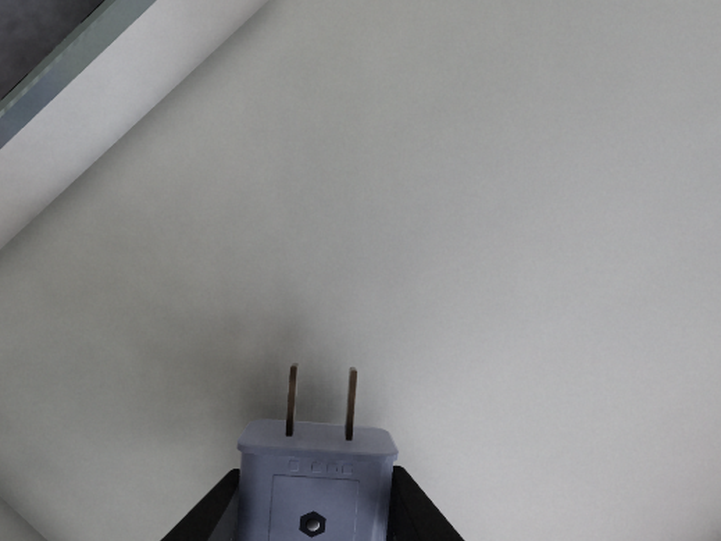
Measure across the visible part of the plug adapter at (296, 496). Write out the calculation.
True size ~ 3.0 cm
Endpoints: (238, 493), (388, 501)
Size in the image = sqrt((388 - 238)**2 + (501 - 493)**2) = 150 px
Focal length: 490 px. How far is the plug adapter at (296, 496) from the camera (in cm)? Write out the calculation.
Distance from the camera = focal length * true size / size in the image = 490 * 3.0 / 150 = 9.8 cm
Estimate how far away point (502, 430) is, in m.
0.130
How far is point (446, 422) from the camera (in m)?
0.129
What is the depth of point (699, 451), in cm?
13.3
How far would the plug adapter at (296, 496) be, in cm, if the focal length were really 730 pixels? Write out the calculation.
Distance from the camera = focal length * true size / size in the image = 730 * 3.0 / 150 = 14.6 cm
